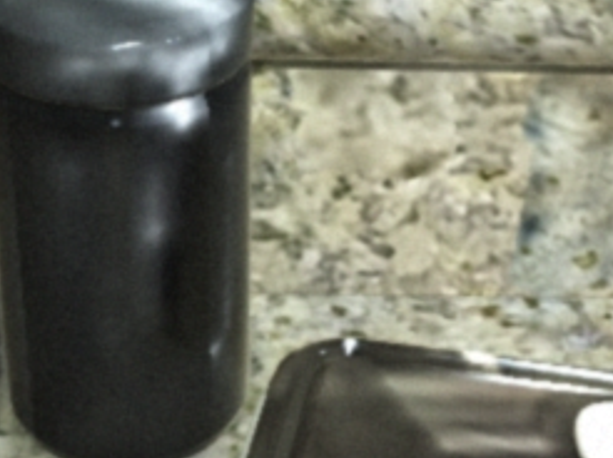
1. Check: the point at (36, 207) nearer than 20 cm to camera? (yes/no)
no
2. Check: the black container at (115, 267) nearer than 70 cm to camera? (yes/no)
yes
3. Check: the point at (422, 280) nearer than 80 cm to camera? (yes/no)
yes
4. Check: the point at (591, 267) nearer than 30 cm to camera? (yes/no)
no
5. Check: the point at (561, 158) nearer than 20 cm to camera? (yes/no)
no
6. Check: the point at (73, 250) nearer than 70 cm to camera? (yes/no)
yes
